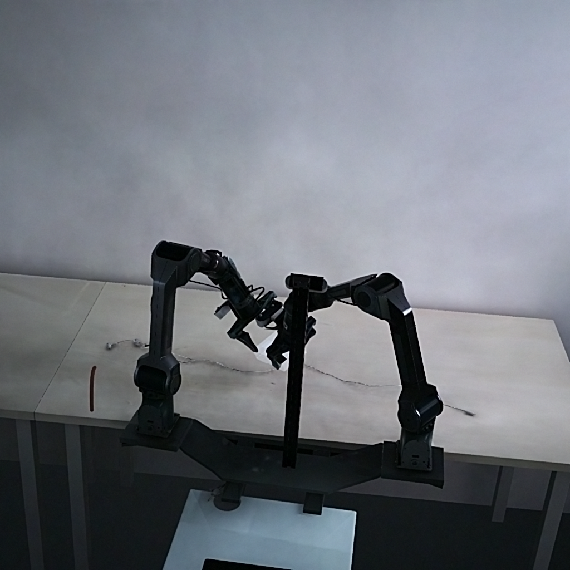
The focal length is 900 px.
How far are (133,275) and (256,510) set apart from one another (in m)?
1.09

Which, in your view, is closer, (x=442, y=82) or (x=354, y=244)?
(x=442, y=82)

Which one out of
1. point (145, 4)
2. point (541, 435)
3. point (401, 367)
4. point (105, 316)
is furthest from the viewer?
point (105, 316)

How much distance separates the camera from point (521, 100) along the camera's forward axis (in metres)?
2.46

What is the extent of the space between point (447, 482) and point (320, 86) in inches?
56.66

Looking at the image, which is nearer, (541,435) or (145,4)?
(541,435)

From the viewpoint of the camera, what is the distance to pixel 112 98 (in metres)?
2.55

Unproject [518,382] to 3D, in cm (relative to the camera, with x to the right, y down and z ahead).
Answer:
(63.3, 26.3, 244.8)

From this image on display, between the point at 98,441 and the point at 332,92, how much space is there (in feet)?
4.82

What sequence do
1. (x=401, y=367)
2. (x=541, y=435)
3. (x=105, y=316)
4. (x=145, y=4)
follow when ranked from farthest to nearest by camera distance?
(x=105, y=316), (x=145, y=4), (x=541, y=435), (x=401, y=367)

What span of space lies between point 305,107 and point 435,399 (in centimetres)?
94.5

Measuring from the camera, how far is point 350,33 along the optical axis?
7.936 ft

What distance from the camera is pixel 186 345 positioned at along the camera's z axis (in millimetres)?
2523

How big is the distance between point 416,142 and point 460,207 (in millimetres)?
238

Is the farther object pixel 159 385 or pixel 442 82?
pixel 442 82

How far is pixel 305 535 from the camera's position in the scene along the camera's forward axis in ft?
6.19

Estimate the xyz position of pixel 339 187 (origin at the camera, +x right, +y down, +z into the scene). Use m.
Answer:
(0.159, -0.282, 2.624)

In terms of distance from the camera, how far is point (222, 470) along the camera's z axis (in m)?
2.03

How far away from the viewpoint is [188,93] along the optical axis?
2.53 m

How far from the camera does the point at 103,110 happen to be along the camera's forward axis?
257.2cm

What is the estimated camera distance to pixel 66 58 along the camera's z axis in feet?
8.24

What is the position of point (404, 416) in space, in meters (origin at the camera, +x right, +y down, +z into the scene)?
(0.264, 0.290, 1.994)

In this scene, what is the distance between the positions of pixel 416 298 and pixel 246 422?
0.80 m
